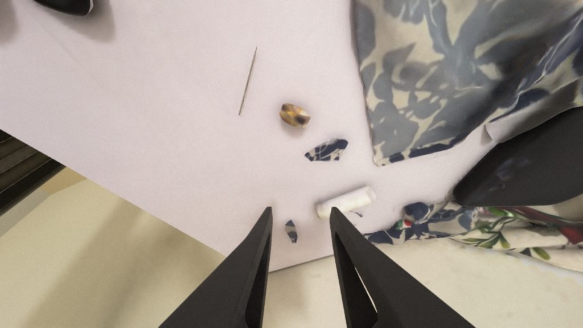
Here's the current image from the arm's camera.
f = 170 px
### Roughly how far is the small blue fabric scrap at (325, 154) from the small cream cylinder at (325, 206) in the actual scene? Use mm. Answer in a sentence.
As the crow flies, the small blue fabric scrap at (325, 154) to the small cream cylinder at (325, 206) is 59 mm.

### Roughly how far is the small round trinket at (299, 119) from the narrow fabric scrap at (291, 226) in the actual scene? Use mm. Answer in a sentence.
As the crow flies, the small round trinket at (299, 119) to the narrow fabric scrap at (291, 226) is 143 mm.

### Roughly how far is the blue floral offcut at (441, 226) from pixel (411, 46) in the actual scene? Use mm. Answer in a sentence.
As the crow flies, the blue floral offcut at (441, 226) to pixel (411, 46) is 220 mm.

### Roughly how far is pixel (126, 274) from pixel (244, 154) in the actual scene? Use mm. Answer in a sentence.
As the crow flies, pixel (126, 274) to pixel (244, 154) is 517 mm.

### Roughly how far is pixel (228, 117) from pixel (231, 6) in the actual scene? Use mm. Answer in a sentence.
As the crow flies, pixel (228, 117) to pixel (231, 6) is 53 mm.

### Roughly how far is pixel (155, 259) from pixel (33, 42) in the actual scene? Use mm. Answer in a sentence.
As the crow flies, pixel (155, 259) to pixel (33, 42) is 473 mm.

